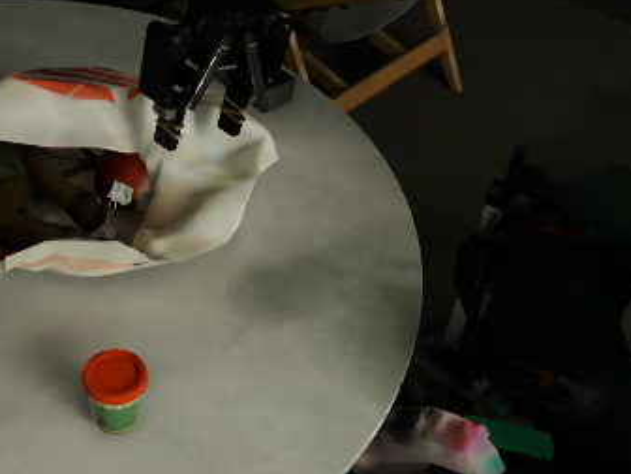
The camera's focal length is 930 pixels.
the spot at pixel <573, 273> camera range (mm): 999
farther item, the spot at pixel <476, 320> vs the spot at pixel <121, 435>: spot at pixel <476, 320>
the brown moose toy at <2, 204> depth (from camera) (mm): 832
